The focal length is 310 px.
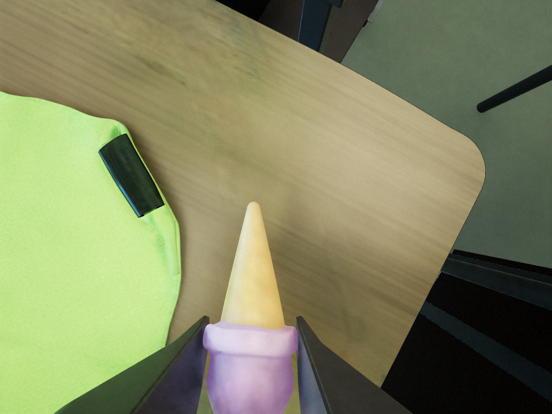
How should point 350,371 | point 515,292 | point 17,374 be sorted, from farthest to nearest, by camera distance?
point 515,292, point 17,374, point 350,371

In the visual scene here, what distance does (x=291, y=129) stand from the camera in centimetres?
19.2

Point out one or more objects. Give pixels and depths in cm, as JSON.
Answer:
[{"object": "purple ice cream cone", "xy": [237, 375], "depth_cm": 11.3}]

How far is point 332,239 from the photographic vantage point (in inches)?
7.51

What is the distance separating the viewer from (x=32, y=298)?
18.6cm

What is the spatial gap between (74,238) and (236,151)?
0.11 metres

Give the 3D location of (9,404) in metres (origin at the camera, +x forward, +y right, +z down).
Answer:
(0.185, -0.160, 0.118)

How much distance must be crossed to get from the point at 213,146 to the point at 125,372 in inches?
5.22

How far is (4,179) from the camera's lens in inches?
7.37

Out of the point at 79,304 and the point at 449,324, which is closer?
the point at 79,304

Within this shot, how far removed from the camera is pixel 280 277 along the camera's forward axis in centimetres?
19.0

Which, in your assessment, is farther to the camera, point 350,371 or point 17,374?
point 17,374

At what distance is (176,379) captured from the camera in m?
0.10

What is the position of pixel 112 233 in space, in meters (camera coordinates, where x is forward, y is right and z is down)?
(0.187, -0.100, 0.016)

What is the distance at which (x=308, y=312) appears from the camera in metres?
0.19

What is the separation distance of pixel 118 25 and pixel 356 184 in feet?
0.58

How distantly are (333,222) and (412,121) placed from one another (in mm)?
81

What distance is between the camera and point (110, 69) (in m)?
0.19
